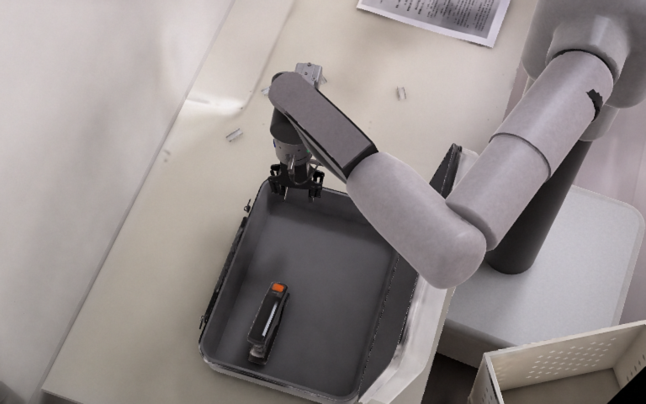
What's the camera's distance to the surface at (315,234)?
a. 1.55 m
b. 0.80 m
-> a
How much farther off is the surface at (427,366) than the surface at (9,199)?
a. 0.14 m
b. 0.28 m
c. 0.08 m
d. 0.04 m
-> b
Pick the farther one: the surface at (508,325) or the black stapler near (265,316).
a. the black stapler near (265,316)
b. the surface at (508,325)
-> b
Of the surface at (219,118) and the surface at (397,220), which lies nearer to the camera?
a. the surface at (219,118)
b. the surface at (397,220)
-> b
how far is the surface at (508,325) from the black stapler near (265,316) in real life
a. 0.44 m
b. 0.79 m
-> b
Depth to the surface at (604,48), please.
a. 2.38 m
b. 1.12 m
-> b
